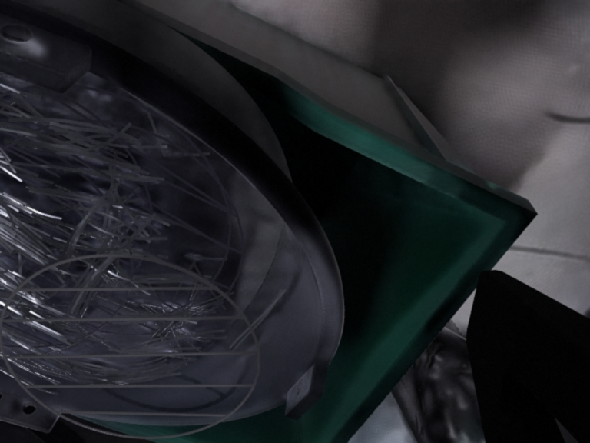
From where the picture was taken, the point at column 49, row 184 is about 376 mm away.
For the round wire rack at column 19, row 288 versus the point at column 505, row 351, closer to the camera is the point at column 505, row 351.
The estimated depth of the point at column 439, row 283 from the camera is 451 mm.
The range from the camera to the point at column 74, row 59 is 216 mm.
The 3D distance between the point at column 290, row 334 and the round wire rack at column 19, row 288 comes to 191 mm.
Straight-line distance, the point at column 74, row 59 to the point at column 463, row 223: 326 mm.
